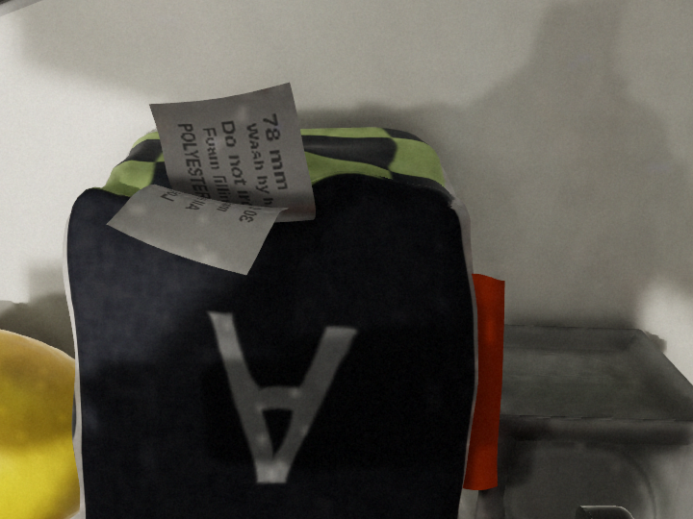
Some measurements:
The straight-line distance between the gripper tips and the surface at (7, 135) is thirteen centimetres.
From the current fingertip position, the soft block seen at (314, 293) is reached by moving one centimetre right, two centimetres up and three centimetres forward.
Counting only the direction the gripper points, the surface at (499, 74) is ahead of the jaw tips by eleven centimetres.
To line up with the surface at (71, 251), the gripper must shift left.
To aim directly at the surface at (499, 74), the end effector must shift, in its own camera frame, up.
